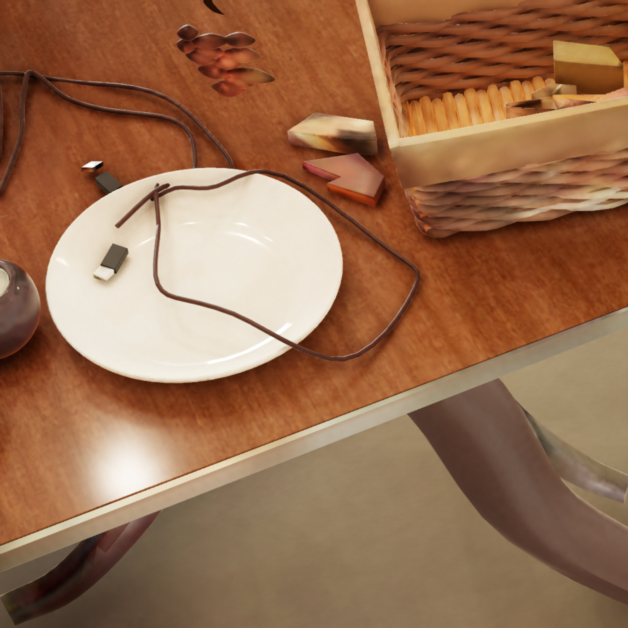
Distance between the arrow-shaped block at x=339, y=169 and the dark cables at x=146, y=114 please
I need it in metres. They're about 0.18 meters apart.
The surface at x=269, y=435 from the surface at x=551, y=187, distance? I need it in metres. Roughly 0.29 meters.
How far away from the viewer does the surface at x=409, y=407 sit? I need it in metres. Depth: 1.77 meters.
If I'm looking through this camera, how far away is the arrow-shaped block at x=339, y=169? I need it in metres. Looks like 1.91 meters.
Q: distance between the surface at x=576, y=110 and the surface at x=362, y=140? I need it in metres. They're about 0.21 meters apart.
